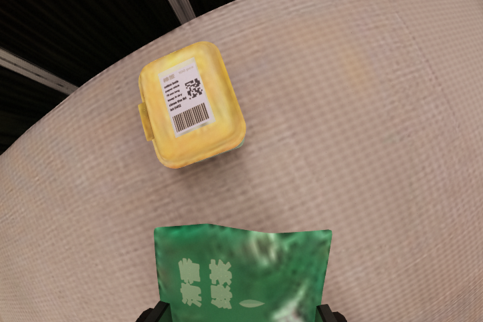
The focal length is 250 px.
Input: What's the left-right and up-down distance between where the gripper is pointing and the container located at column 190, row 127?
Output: left by 3.7 centimetres, then up by 11.1 centimetres
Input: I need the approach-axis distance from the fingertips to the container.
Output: about 4.1 centimetres
